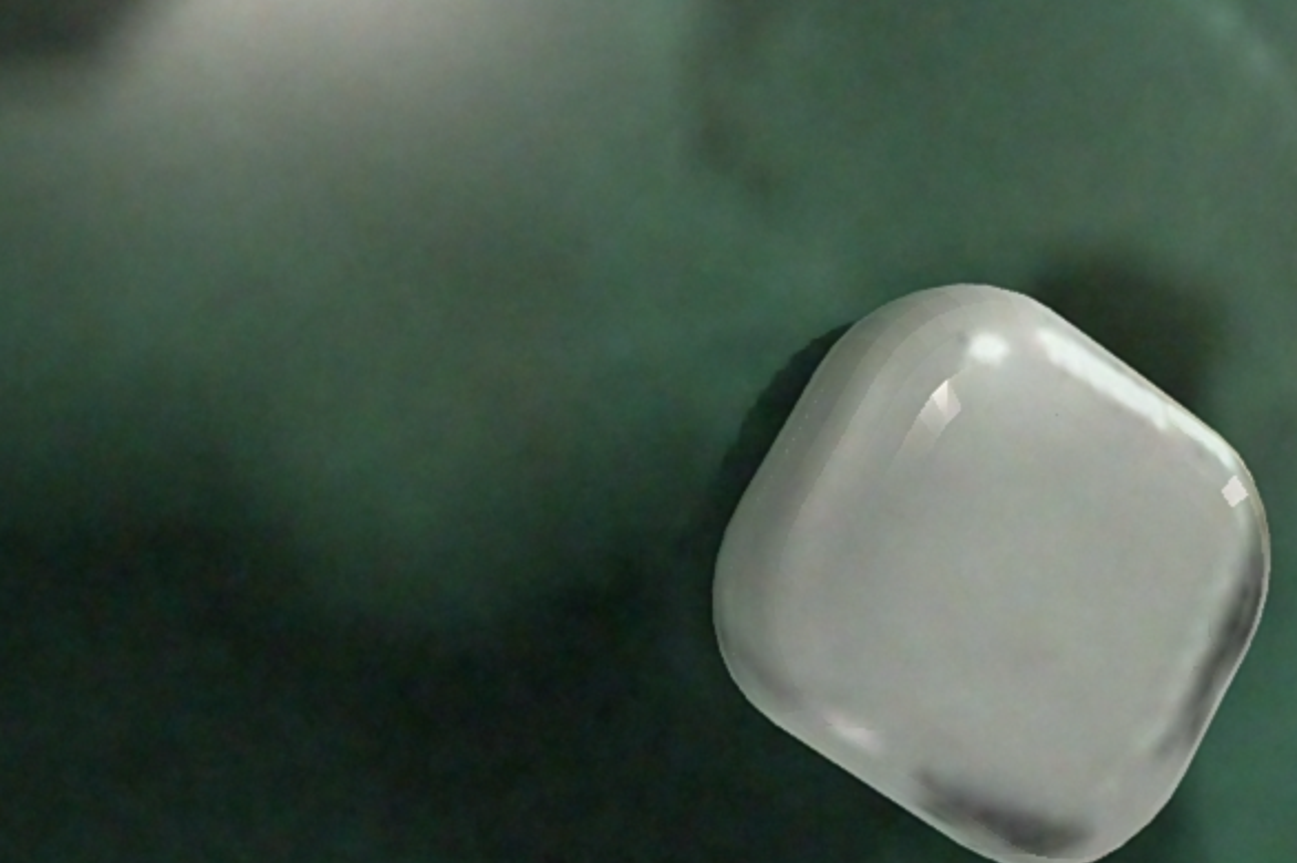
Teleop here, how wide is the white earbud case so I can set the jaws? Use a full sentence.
To grasp the white earbud case, the gripper must open about 5.1 cm.

